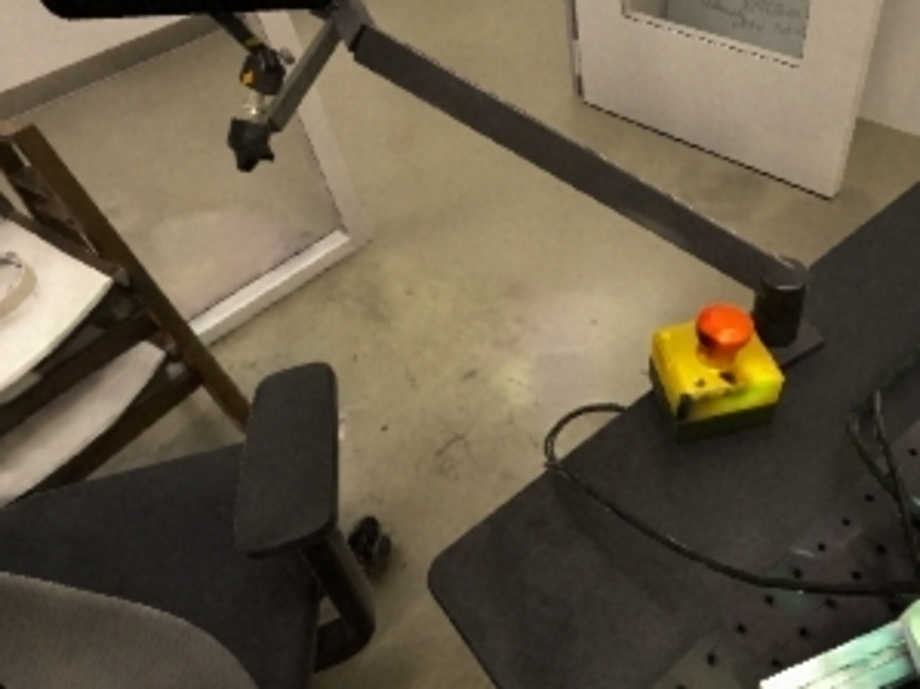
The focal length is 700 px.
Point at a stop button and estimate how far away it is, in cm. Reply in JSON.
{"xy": [715, 349], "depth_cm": 47.5}
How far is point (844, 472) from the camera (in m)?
0.492
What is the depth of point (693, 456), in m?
0.512
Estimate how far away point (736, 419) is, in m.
0.511
